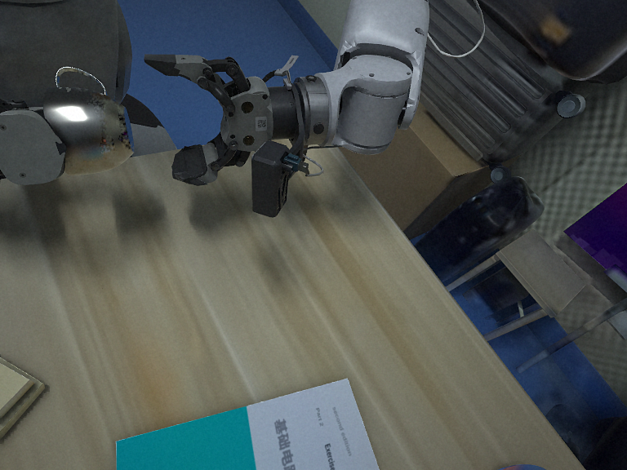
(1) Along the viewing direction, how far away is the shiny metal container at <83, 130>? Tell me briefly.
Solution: Roughly 30.5 centimetres from the viewpoint.
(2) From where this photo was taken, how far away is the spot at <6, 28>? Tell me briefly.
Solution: Depth: 37.9 centimetres.
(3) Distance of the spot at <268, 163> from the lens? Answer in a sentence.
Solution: The spot at <268, 163> sits about 30.2 centimetres away.
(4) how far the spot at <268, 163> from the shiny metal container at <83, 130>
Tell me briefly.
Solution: Somewhere around 16.5 centimetres.
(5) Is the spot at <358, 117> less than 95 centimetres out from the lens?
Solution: yes
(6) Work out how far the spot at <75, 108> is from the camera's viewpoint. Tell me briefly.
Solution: Somewhere near 30.3 centimetres.
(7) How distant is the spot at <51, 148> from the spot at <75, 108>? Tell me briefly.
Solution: Somewhere around 4.1 centimetres.
